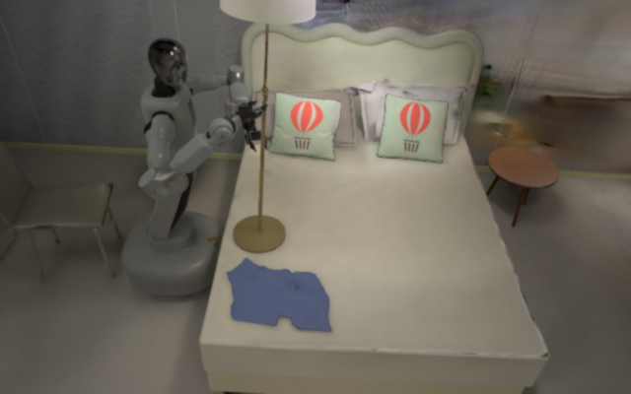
In this image, the depth of the green cushion seen at (x=403, y=121) is roughly 3.30 m.
In this image, the depth of point (x=334, y=97) is roughly 3.51 m.
In this image, the depth of the round side table seen at (x=495, y=162) is roughly 3.57 m.
In this image, the depth of point (x=265, y=272) is roughly 2.49 m.
In this image, the depth of point (x=326, y=297) is roughly 2.40 m.
In this image, the depth of point (x=417, y=383) is roughly 2.38 m.
Looking through the camera, point (x=359, y=89) is about 3.49 m away.
